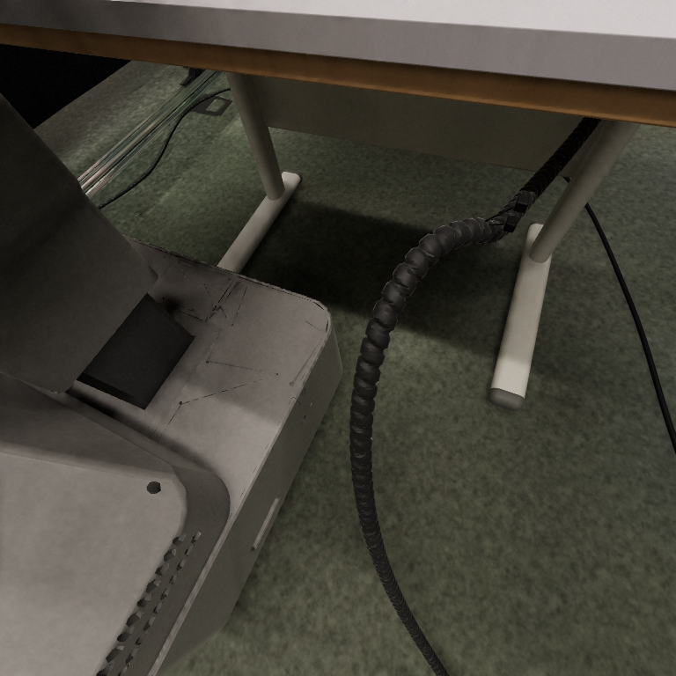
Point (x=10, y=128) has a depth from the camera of 21.9cm.
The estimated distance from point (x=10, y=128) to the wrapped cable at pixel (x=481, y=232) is 30.7cm.
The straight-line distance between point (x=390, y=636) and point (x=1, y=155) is 72.1cm.
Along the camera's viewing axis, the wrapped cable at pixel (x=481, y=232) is 18.8cm out.
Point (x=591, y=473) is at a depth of 59.2cm.
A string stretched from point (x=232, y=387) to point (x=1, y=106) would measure 33.3cm.
